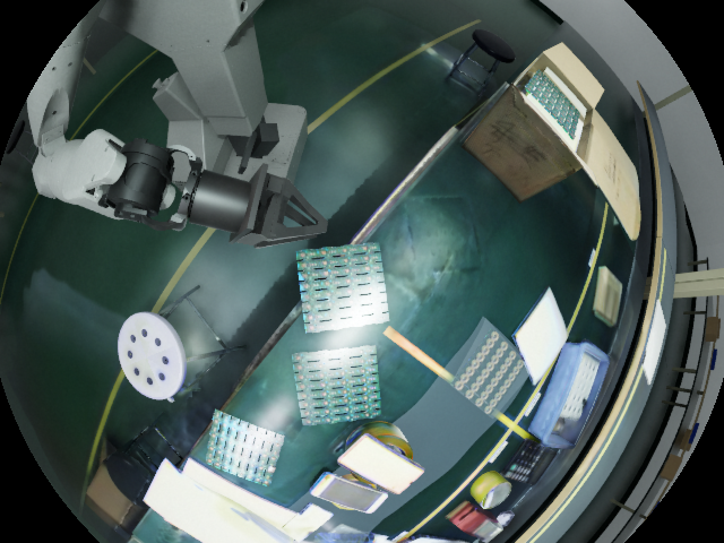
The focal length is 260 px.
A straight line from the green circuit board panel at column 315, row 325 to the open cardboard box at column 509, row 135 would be 48.2 centimeters long.
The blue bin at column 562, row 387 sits 42.4 centimeters from the camera.
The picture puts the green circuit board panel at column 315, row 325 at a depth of 40.2 centimeters.
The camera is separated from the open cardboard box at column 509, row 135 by 37.8 centimeters.
